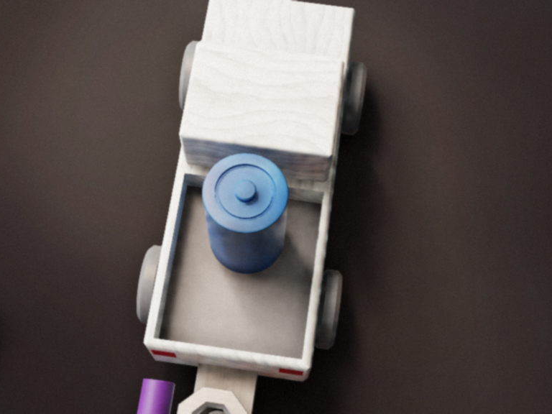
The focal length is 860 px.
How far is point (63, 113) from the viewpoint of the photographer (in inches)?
17.41

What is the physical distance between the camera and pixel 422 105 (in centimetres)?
44.8

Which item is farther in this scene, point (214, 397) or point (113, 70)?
point (113, 70)

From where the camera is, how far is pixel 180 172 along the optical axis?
14.86 inches

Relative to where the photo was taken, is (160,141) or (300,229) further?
(160,141)

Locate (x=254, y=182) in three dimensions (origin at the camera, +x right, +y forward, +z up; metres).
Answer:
(-0.008, 0.332, 0.009)

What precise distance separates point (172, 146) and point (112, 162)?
0.031 m

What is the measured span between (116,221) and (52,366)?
0.076 meters

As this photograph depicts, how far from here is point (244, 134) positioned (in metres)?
0.351

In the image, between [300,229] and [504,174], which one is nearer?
[300,229]

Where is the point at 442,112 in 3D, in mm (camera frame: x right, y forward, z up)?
(87, 447, 49)

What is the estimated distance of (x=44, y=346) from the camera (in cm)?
40.1

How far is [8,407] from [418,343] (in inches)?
7.55

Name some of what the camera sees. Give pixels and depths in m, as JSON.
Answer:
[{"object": "thick blue cylinder", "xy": [253, 203], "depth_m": 0.329}]

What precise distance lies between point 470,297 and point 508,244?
0.034 m

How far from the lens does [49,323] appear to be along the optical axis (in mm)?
404

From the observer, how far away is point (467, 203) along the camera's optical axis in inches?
16.91

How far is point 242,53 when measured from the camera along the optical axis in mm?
364
